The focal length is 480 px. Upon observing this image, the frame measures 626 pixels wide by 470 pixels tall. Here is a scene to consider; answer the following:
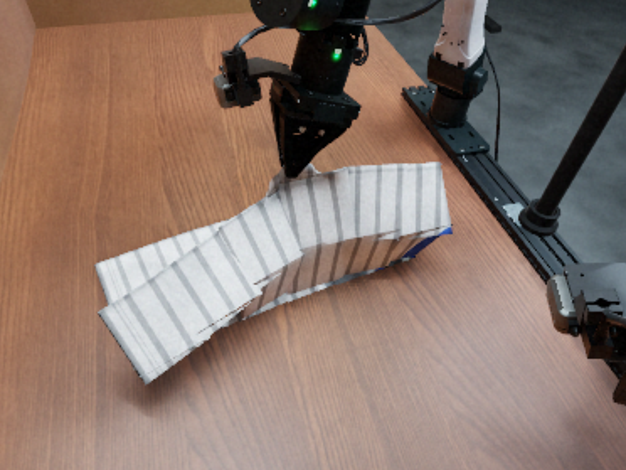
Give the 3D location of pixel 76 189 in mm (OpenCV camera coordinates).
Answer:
(-363, -71, 719)

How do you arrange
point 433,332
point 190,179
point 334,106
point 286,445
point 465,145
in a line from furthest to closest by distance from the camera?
point 465,145
point 190,179
point 433,332
point 286,445
point 334,106

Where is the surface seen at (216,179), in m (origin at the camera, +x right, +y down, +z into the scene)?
(-0.156, -0.090, 0.757)

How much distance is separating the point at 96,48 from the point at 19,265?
1.994 ft

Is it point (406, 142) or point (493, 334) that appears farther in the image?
point (406, 142)

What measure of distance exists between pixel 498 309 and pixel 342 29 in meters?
0.405

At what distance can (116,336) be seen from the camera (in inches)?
17.61

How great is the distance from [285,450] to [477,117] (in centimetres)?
209.8

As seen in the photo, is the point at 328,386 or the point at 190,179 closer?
the point at 328,386

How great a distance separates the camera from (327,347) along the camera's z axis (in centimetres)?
57.4

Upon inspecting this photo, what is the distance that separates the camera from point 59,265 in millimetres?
624

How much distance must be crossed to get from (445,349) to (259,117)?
529 mm

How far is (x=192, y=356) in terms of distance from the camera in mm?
554

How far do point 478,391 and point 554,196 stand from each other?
28.9 cm

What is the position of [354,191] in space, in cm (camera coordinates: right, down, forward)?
(4.7, -5.2, 55.6)

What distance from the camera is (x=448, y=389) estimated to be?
1.810 feet

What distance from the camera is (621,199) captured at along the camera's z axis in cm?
193.8

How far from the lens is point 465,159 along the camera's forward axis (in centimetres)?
80.8

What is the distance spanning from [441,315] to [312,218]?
0.703ft

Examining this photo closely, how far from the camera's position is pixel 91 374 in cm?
53.0

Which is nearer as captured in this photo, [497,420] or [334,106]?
[334,106]

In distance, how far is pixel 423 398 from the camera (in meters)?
0.543

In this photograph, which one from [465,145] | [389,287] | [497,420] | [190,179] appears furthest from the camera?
[465,145]
